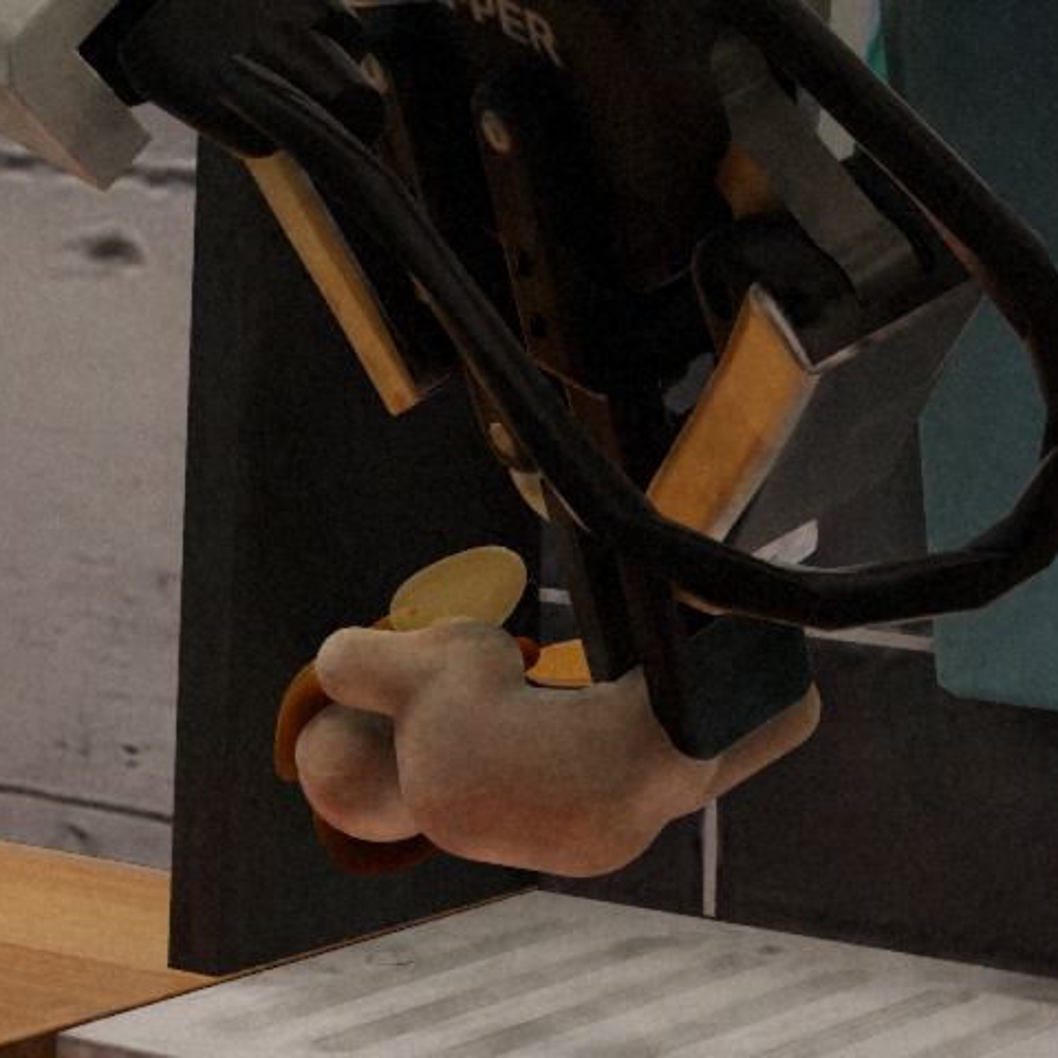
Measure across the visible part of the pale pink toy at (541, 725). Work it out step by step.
Actual size ≈ 5.0 cm
Edges: (430, 564), (633, 859)
Size in the image = √((633 − 430)² + (859 − 564)²) = 358 px
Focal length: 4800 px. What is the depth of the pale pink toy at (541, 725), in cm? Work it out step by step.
Depth = focal length × actual size ÷ size in the image = 4800 × 5.0 ÷ 358 = 67.0 cm
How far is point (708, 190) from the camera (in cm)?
55.6
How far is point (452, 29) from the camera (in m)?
0.575
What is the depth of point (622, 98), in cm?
54.9
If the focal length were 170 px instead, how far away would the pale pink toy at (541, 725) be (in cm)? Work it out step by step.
Depth = focal length × actual size ÷ size in the image = 170 × 5.0 ÷ 358 = 2.4 cm
